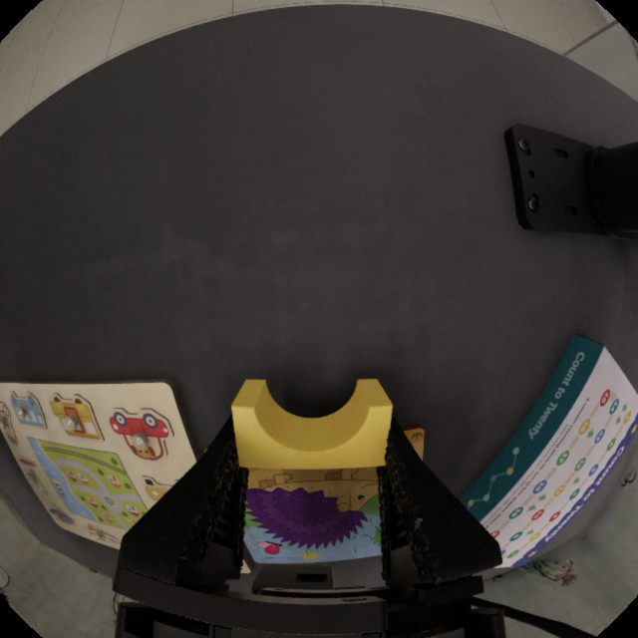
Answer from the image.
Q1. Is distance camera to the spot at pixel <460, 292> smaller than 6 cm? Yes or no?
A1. no

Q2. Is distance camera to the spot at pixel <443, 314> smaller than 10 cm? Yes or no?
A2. no

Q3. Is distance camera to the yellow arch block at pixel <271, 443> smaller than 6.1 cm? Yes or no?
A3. no

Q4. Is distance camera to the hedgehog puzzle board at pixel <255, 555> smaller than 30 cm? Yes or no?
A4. yes

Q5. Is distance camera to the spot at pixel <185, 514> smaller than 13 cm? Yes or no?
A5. yes

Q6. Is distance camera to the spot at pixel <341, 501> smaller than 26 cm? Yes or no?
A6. yes

